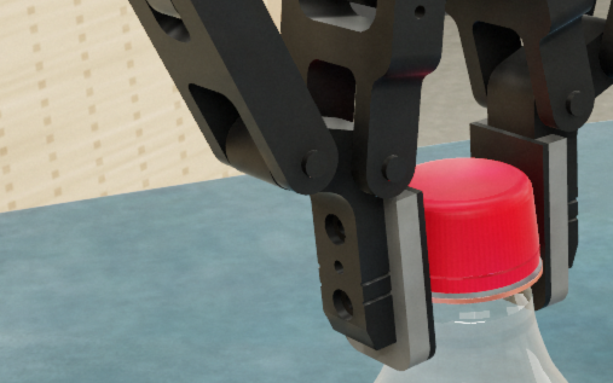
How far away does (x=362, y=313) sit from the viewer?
0.334 m

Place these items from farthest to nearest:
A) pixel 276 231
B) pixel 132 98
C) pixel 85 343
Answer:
pixel 132 98
pixel 276 231
pixel 85 343

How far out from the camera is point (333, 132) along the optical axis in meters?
0.318

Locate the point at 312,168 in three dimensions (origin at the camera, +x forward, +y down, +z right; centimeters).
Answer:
(30.8, -0.4, 0.1)

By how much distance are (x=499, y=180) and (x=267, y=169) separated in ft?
0.179

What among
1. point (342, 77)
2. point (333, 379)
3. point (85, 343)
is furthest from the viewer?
point (85, 343)

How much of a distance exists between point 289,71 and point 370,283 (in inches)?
2.03

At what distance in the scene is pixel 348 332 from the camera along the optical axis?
0.342 metres

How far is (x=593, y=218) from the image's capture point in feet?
3.421

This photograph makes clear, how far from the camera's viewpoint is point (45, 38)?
1.623 meters

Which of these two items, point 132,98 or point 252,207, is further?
point 132,98

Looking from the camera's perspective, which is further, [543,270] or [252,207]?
[252,207]

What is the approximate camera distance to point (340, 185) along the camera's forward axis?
1.055 ft

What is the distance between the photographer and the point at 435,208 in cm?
33.4

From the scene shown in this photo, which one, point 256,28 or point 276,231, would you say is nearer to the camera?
point 256,28

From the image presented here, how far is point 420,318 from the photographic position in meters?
0.337

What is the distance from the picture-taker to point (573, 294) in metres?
0.946

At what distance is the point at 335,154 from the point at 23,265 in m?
0.762

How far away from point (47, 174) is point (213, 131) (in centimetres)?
135.7

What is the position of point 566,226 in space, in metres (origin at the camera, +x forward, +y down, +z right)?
(0.356, 0.007, 0.054)

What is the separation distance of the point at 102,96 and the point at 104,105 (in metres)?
0.011

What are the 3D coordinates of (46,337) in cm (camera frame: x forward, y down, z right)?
(95.3, 8.1, -14.3)

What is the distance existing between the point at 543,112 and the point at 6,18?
4.226 feet
